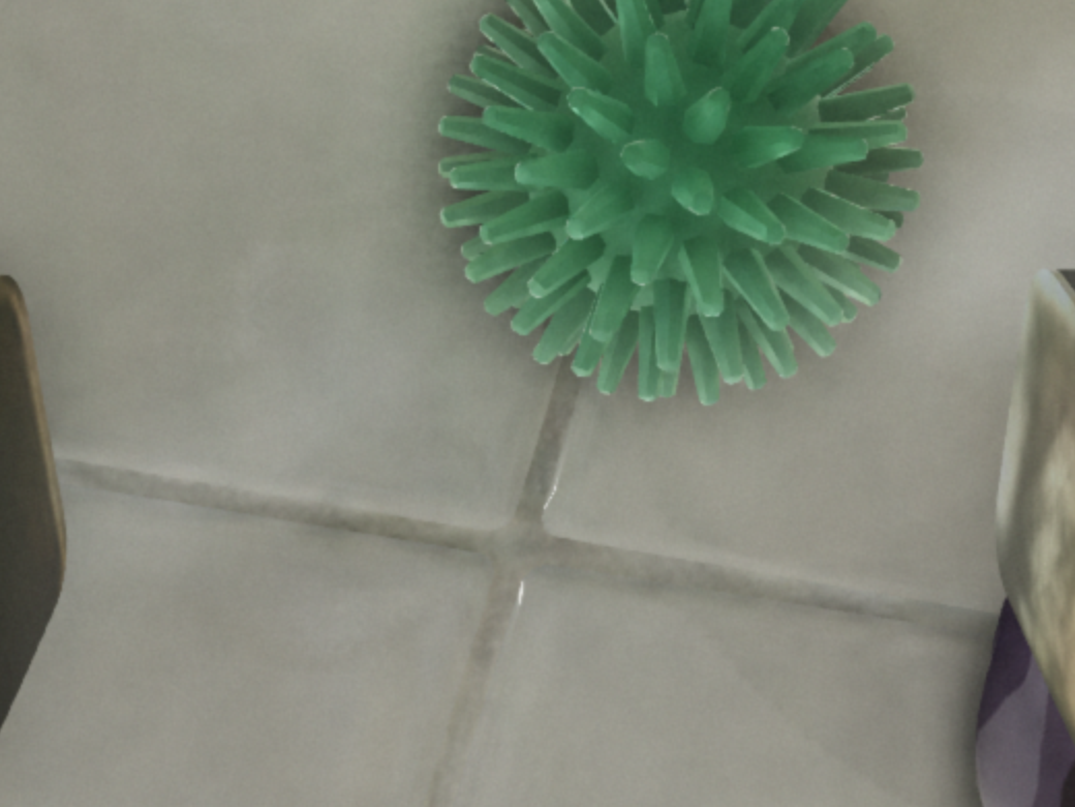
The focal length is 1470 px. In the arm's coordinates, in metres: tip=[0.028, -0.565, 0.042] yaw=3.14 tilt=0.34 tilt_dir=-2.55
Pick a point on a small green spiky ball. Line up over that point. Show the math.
Small green spiky ball: at (660, 100)
Spot straight below the gripper: (409, 217)
Gap right in the image ≈ 0.014 m
Gap up in the image ≈ 0.014 m
Image right, in the arm's axes = (cos(yaw), sin(yaw)) = (cos(3.14), sin(3.14)) = (-1.000, 0.002)
Image up, in the arm's axes = (-sin(yaw), cos(yaw)) = (-0.002, -1.000)
Move = gap right × image right + gap up × image up = 0.014 × (-1.000, 0.002) + 0.014 × (-0.002, -1.000) = (-0.014, -0.014) m
New position = tip + move = (0.028, -0.565) + (-0.014, -0.014) = (0.014, -0.579) m
Distance to move = √((-0.014)² + (-0.014)²) = 0.01980 m
Lined up to begin with (within 0.02 m)? 0.01980 < 0.02, so yes
